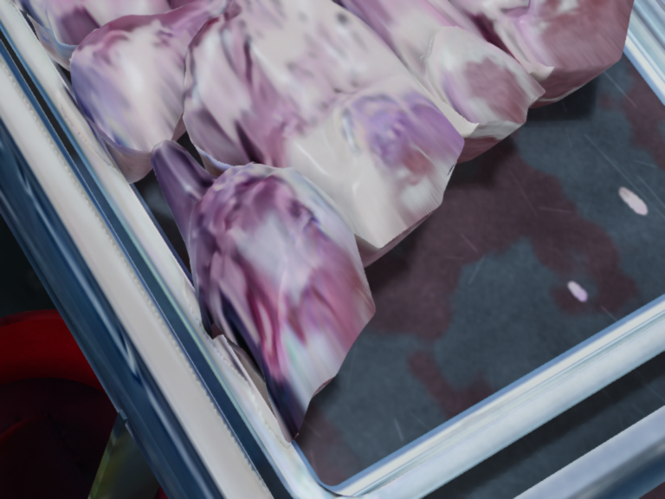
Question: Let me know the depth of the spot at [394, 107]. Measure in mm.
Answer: about 757 mm

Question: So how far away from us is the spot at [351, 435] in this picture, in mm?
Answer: about 777 mm

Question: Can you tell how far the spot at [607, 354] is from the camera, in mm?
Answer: about 782 mm

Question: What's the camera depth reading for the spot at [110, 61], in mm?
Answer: about 733 mm

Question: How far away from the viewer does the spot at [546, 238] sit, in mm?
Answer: about 859 mm

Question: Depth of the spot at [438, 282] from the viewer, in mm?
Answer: about 830 mm

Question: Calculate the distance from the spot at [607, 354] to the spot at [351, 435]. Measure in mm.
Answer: about 147 mm

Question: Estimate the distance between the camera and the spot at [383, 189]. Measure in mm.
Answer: about 740 mm

